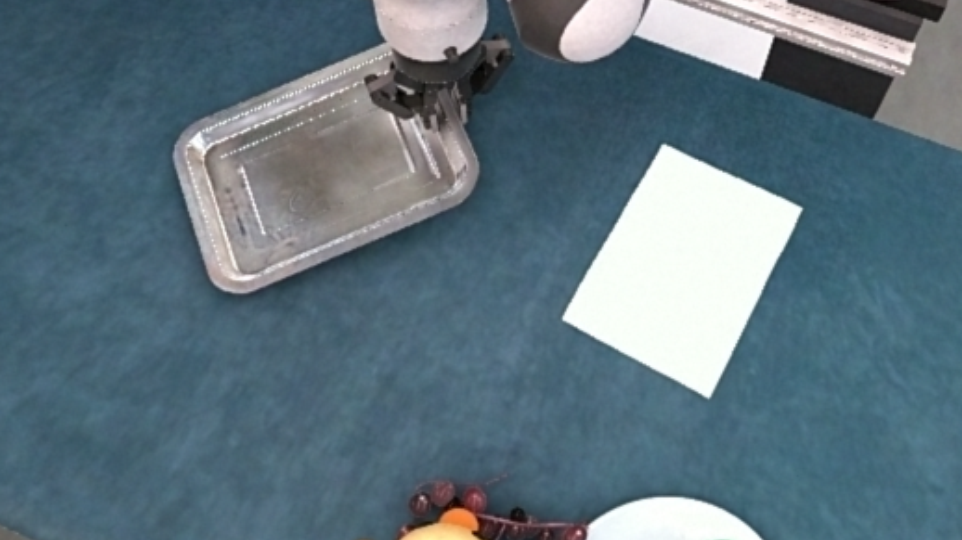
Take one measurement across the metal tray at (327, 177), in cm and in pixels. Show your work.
Real span ~ 26.0 cm
Edge pixels: (191, 219), (456, 110)
Span in the image = sqrt((456 - 191)**2 + (219 - 110)**2) = 287 px
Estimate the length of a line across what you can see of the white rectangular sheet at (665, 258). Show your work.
Real span ~ 14.7 cm
Edge pixels: (613, 232), (755, 303)
Span in the image = sqrt((755 - 613)**2 + (303 - 232)**2) = 159 px
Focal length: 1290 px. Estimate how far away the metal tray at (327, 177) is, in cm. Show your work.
Depth = focal length * real span / span in the image = 1290 * 26.0 / 287 = 116.9 cm
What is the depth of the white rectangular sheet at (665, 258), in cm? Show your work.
Depth = focal length * real span / span in the image = 1290 * 14.7 / 159 = 119.3 cm
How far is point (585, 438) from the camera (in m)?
1.11
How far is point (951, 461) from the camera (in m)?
1.12
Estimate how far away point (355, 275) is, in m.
1.17
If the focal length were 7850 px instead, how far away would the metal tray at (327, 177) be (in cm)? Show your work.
Depth = focal length * real span / span in the image = 7850 * 26.0 / 287 = 711.1 cm
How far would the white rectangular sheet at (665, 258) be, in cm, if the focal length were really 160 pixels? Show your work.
Depth = focal length * real span / span in the image = 160 * 14.7 / 159 = 14.8 cm
